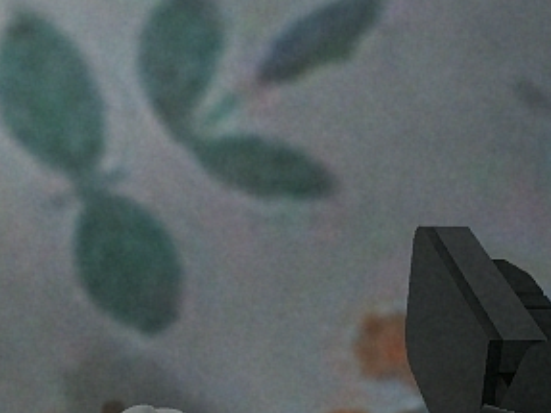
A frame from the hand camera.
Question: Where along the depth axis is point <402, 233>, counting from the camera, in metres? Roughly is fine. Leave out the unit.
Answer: 0.24

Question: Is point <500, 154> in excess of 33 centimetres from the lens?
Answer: no

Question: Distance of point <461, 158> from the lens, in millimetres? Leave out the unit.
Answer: 238

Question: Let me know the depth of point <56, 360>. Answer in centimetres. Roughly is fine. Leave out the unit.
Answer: 25

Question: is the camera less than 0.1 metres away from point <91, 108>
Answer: no

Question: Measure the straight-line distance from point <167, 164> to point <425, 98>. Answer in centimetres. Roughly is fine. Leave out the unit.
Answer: 6

